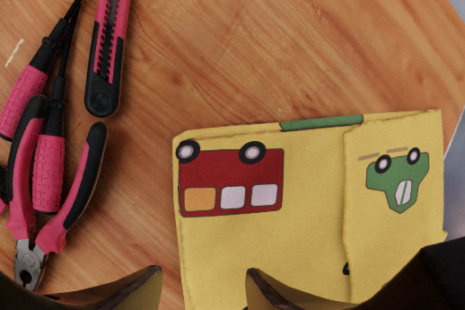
Q: Estimate the straight-line distance from the gripper tips to the spot at pixel (136, 191).
A: 4.0 inches.
Q: Say whether the arm needs to shift left or right to align with the spot at pixel (387, 225).
A: Right.
Q: The gripper must shift which way to line up with the spot at pixel (234, 212), left or right?
A: Right.
Q: How much further along its pointing direction must the tool tip go to reach the level of the spot at pixel (234, 212)?
A: 3.2 inches.
Q: what's the forward distance to the spot at pixel (387, 225) from the fingertips along the approach axis
A: 3.4 inches.
